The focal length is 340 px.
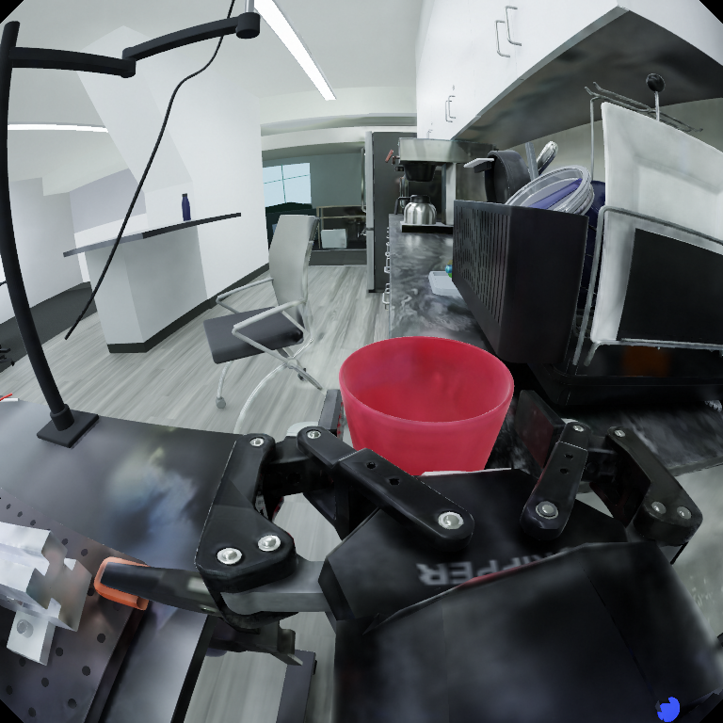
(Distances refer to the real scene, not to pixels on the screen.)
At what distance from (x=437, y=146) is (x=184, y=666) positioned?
168.1 cm

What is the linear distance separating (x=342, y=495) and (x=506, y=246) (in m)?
0.203

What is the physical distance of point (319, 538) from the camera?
1.067 meters

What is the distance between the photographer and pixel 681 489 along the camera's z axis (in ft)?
0.227

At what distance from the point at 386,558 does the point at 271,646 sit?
19.2 cm

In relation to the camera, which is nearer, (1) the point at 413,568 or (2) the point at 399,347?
(1) the point at 413,568

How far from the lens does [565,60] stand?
0.362 m

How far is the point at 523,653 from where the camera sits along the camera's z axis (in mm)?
26

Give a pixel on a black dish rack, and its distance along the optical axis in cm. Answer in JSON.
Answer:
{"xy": [667, 355], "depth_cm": 31.0}

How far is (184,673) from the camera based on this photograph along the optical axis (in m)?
0.111

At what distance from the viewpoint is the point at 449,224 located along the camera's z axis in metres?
1.471

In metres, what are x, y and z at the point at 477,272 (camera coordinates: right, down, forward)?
(0.111, -0.085, 0.305)

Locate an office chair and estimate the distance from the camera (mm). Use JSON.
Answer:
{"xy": [295, 250], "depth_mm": 1395}

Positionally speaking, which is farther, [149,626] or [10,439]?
[10,439]

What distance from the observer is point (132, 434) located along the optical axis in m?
0.298

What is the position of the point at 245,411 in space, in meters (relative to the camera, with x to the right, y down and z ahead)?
(-0.491, 0.213, 1.374)

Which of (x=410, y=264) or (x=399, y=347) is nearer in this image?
(x=399, y=347)

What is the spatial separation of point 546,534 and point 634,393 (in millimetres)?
255

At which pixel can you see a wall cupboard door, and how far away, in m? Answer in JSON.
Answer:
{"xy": [538, 19], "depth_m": 0.331}

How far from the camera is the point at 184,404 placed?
5.907ft
